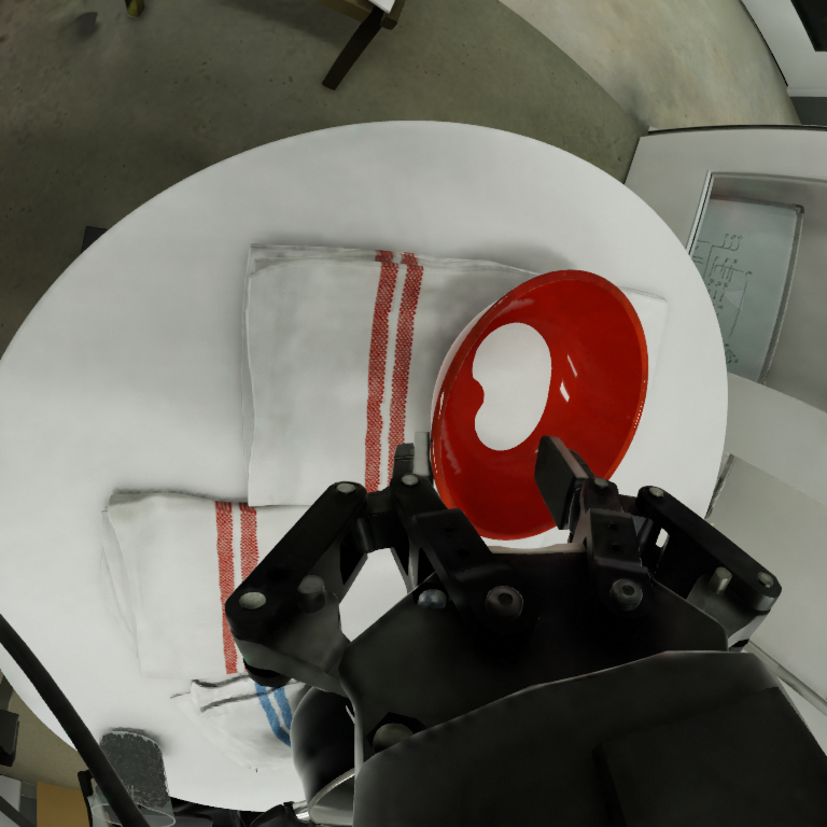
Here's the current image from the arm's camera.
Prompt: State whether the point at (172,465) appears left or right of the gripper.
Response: The point at (172,465)? left.

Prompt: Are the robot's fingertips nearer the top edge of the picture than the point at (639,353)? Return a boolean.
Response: False.

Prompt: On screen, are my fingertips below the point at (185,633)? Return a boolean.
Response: False.

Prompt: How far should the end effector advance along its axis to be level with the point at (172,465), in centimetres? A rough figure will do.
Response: That'd be 3 centimetres.

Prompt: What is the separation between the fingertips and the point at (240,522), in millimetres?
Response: I'd put it at 147 millimetres.

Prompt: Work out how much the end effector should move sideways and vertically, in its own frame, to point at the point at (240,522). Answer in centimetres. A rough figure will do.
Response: Move 13 centimetres left and 6 centimetres down.

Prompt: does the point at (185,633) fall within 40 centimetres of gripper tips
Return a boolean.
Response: true

